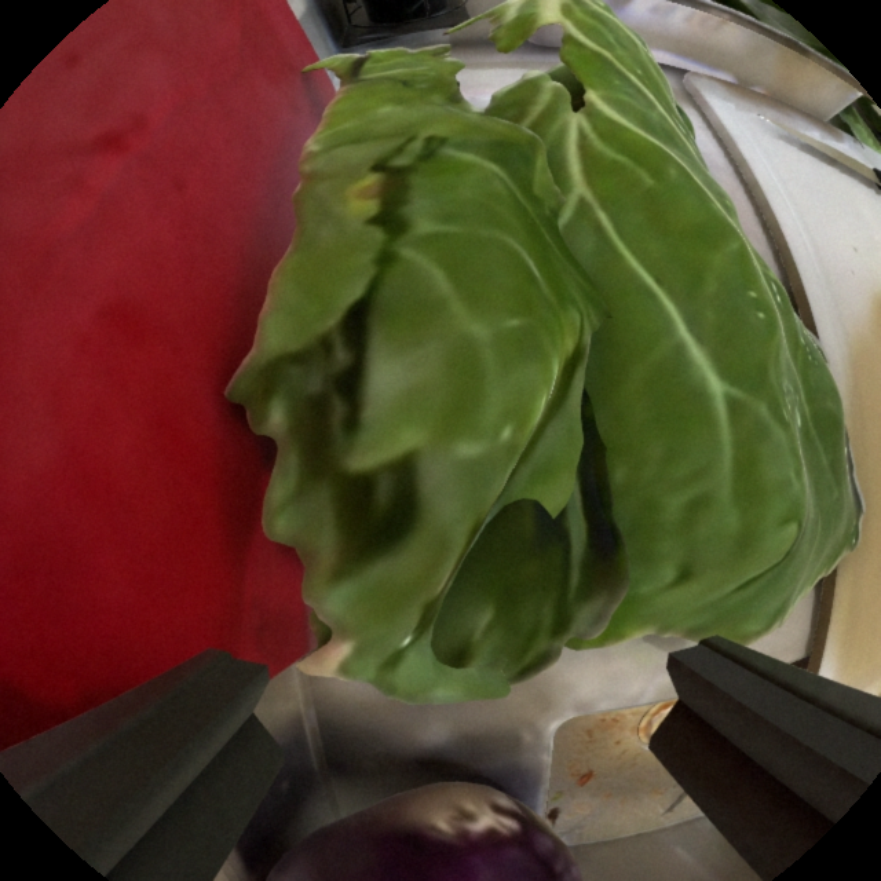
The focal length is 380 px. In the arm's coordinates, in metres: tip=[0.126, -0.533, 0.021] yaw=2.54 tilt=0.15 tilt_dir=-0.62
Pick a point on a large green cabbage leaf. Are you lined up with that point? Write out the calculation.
Large green cabbage leaf: at (493, 602)
Where the gripper would land: (479, 647)
Gap right in the picture ≈ 0.003 m
Gap up in the picture ≈ 0.013 m
Picture right, in the arm's axes = (cos(yaw), sin(yaw)) = (cos(2.54), sin(2.54)) = (-0.824, 0.566)
Picture up, in the arm's axes = (-sin(yaw), cos(yaw)) = (-0.566, -0.824)
Move = gap right × picture right + gap up × picture up = 0.003 × (-0.824, 0.566) + 0.013 × (-0.566, -0.824) = (-0.010, -0.009) m
Goal = tip + move = (0.126, -0.533) + (-0.010, -0.009) = (0.116, -0.542) m
Distance to move = √((-0.010)² + (-0.009)²) = 0.013 m
Lined up (within 0.02 m)? 0.013 < 0.02, so yes
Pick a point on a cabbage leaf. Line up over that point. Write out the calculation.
Cabbage leaf: at (709, 324)
Where the gripper would land: (479, 647)
Gap right in the picture ≈ 0.060 m
Gap up in the picture ≈ 0.080 m
Picture right, in the arm's axes = (cos(yaw), sin(yaw)) = (cos(2.54), sin(2.54)) = (-0.824, 0.566)
Picture up, in the arm's axes = (-sin(yaw), cos(yaw)) = (-0.566, -0.824)
Move = gap right × picture right + gap up × picture up = 0.060 × (-0.824, 0.566) + 0.080 × (-0.566, -0.824) = (-0.095, -0.032) m
Goal = tip + move = (0.126, -0.533) + (-0.095, -0.032) = (0.031, -0.565) m
Distance to move = √((-0.095)² + (-0.032)²) = 0.100 m
Already lined up (within 0.02 m)? 0.100 ≥ 0.02, so no
